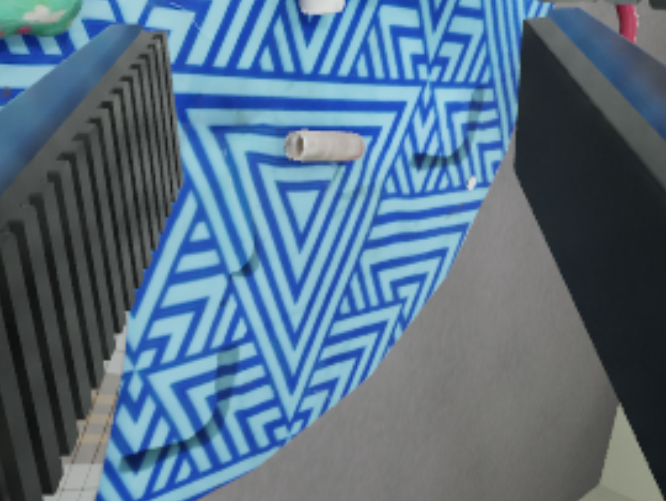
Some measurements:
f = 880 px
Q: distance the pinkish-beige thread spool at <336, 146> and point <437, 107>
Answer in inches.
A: 5.5
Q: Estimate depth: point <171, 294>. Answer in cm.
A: 49.8
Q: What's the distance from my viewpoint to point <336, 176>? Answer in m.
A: 0.583
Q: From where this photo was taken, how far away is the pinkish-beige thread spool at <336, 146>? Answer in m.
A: 0.543
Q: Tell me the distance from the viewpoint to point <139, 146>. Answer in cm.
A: 9.1
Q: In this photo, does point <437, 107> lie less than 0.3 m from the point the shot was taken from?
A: no
